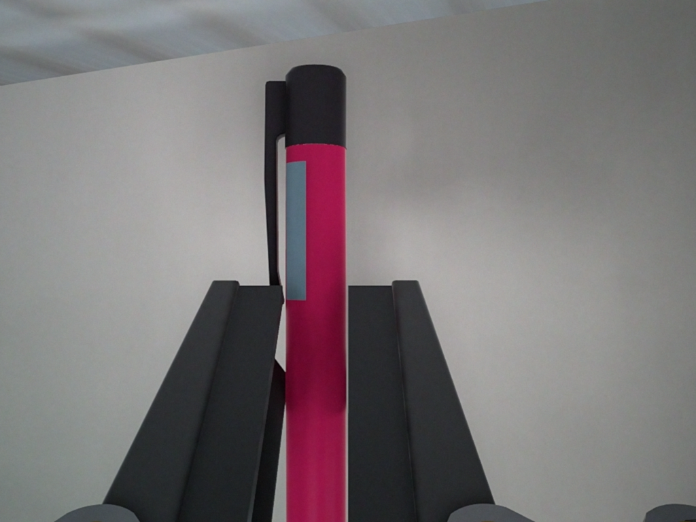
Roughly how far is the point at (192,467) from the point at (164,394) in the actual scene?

1.4 centimeters

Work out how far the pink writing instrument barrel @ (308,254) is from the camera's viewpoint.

13.1 centimeters

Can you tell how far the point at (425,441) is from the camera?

9.4 centimeters

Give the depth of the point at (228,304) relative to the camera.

12.3 centimeters

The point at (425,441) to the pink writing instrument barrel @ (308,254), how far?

4.7 centimeters

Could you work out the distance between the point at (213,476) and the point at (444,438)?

2.9 centimeters

